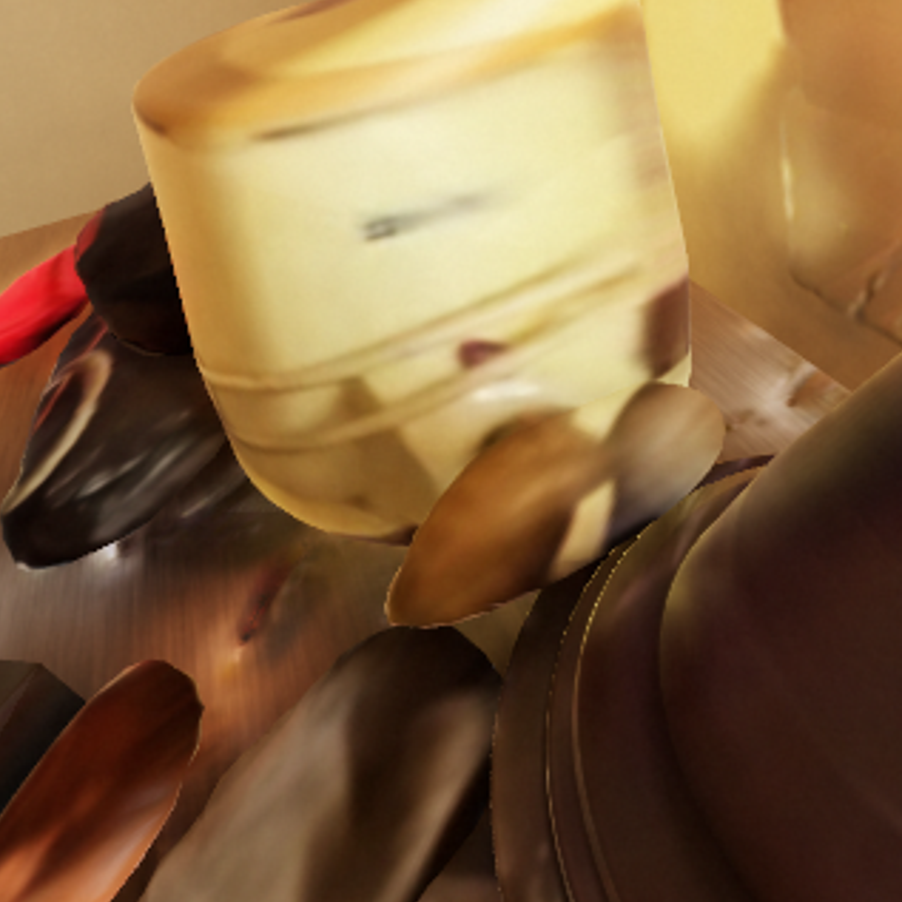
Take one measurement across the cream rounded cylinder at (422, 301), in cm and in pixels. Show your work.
Actual size ≈ 17.7 cm
Endpoints: (196, 360), (682, 235)
Apparent size = √((682 - 196)² + (360 - 235)²) = 502 px
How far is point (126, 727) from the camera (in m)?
0.160
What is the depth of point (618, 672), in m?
0.148
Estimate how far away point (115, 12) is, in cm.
99.6
